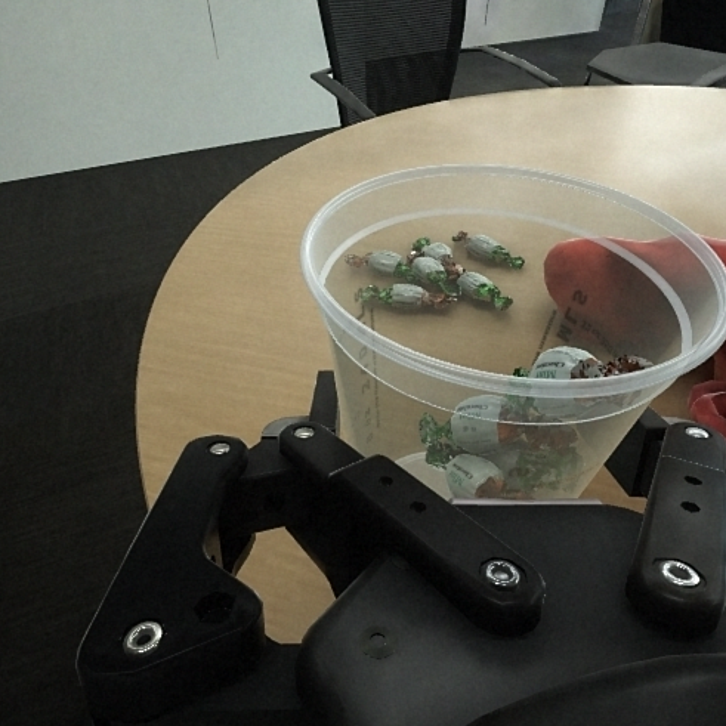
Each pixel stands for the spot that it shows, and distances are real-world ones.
[INFO] the spot at (357, 605) ↔ the spot at (37, 620) distance: 43.3 in
[INFO] d_depth(the spot at (221, 225), the spot at (524, 371)): 11.0 in
[INFO] depth order the spot at (37, 620) vs the spot at (357, 605) - farther: the spot at (37, 620)
